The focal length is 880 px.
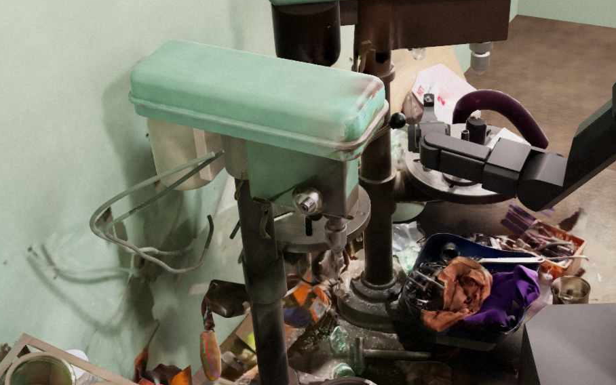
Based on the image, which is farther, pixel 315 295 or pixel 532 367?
pixel 315 295

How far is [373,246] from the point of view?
92.16 inches

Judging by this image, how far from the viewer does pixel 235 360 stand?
6.610ft

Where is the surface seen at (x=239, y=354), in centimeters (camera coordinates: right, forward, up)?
(-18.3, 234.6, -43.2)

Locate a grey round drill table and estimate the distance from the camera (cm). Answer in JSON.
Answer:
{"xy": [302, 240], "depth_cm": 187.5}

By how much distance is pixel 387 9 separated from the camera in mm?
1943

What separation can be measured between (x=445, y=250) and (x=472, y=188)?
1.277 feet

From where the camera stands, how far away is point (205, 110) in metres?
1.572

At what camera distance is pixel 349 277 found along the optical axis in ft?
8.068

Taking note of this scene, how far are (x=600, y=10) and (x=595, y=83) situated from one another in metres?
0.532

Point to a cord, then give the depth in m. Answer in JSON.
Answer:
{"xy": [167, 172], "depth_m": 1.498}

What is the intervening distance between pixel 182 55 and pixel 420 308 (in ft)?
3.153

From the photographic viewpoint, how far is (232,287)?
190.9cm

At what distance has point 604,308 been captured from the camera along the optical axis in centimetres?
205.1

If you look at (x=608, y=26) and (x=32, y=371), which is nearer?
(x=32, y=371)

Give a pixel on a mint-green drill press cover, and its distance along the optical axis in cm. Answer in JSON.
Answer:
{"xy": [186, 88], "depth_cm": 156.6}

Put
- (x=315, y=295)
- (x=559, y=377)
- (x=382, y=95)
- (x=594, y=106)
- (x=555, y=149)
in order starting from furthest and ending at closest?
1. (x=594, y=106)
2. (x=555, y=149)
3. (x=315, y=295)
4. (x=559, y=377)
5. (x=382, y=95)

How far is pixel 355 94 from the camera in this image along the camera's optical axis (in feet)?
4.948

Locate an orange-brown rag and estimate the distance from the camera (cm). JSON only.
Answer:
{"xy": [462, 295], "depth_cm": 222.9}

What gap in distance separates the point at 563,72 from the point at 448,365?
5.490 feet

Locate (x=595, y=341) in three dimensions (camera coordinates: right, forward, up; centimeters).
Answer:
(64.1, 196.7, -33.3)
